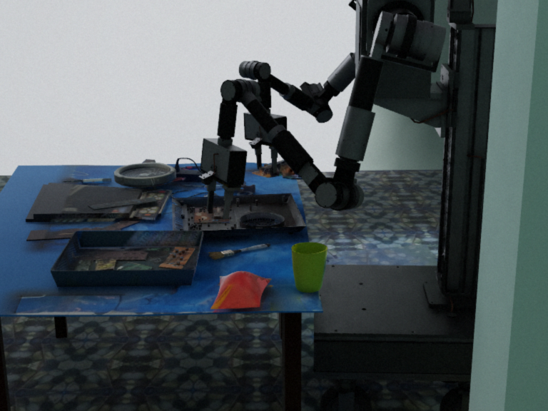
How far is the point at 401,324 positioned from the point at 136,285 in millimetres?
768

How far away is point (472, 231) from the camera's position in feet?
8.139

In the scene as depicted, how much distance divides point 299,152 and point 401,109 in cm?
47.2

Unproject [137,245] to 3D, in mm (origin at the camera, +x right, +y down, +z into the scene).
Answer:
(-363, 105, 2327)

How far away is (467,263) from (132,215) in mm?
979

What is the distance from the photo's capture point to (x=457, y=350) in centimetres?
236.1

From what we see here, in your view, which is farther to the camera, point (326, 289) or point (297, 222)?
point (326, 289)

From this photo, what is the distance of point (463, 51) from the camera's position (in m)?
2.299

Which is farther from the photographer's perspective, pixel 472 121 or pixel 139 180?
pixel 139 180

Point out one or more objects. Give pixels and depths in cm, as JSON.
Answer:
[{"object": "brown circuit board", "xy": [282, 165], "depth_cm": 266.2}, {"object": "black rectangular panel", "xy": [73, 200], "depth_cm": 265.8}, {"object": "green cup", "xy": [302, 268], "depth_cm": 201.3}, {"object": "dark open casing", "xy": [126, 241], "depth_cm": 232.6}, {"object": "round heating coil", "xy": [157, 171], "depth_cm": 288.4}, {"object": "dark rectangular tray", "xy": [277, 203], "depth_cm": 264.1}]

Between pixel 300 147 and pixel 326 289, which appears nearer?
pixel 300 147

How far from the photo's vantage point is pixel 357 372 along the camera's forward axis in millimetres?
2406

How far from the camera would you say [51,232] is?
96.23 inches

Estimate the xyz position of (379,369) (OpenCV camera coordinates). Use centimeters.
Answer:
(28.7, 44.6, 238.9)

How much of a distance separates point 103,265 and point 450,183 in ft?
3.158

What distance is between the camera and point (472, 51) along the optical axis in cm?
229.8

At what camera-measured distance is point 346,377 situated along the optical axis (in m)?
2.405

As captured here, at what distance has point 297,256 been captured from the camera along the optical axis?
2010mm
